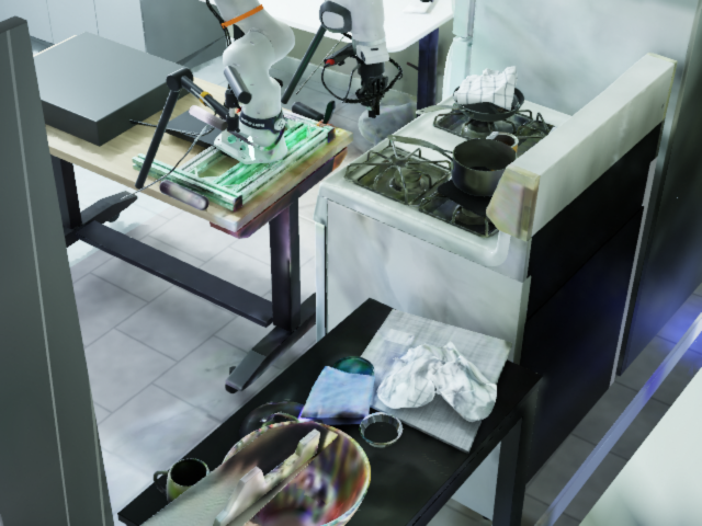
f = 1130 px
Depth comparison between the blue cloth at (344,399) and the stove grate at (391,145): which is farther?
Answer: the stove grate
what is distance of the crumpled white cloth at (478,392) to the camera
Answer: approx. 2.56 m
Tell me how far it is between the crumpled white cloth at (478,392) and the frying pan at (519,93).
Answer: approx. 1.10 m
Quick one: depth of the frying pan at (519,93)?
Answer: approx. 3.31 m
